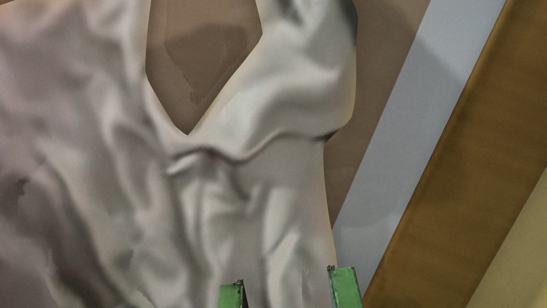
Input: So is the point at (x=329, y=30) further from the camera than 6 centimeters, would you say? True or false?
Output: True.
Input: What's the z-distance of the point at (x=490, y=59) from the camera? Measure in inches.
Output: 5.7 inches.
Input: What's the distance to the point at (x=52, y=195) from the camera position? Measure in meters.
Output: 0.146 meters.
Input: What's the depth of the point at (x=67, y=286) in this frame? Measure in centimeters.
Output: 14.9 centimeters.
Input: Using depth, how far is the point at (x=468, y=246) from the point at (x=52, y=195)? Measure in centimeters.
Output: 12.3 centimeters.
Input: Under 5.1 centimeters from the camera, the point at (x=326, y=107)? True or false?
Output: False.
